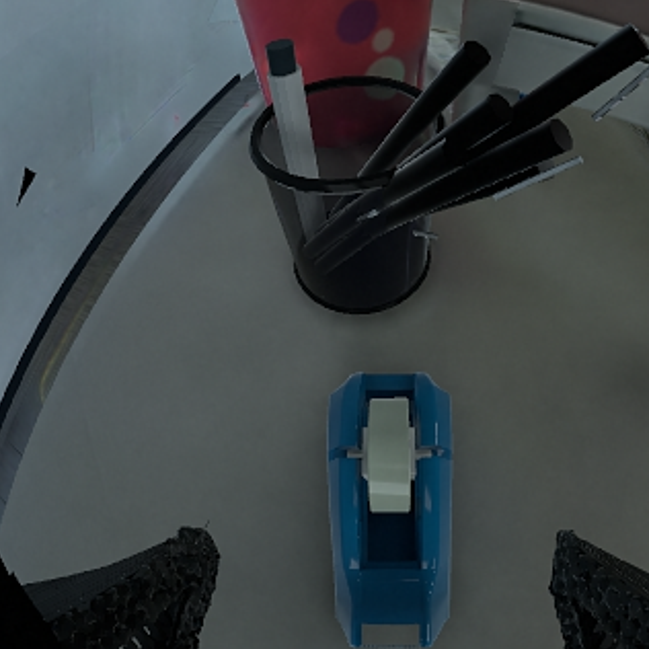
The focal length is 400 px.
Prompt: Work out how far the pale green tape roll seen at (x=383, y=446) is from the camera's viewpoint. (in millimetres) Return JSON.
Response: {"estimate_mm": 130}

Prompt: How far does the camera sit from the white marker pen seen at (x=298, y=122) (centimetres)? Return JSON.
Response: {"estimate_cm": 16.5}

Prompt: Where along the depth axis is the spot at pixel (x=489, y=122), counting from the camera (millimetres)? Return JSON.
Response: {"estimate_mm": 96}

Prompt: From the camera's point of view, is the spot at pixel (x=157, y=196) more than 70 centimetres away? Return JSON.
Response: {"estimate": true}

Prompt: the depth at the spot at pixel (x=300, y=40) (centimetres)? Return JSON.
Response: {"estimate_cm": 21.8}

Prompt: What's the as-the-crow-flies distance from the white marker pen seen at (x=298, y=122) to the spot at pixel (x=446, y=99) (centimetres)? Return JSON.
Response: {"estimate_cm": 7.5}

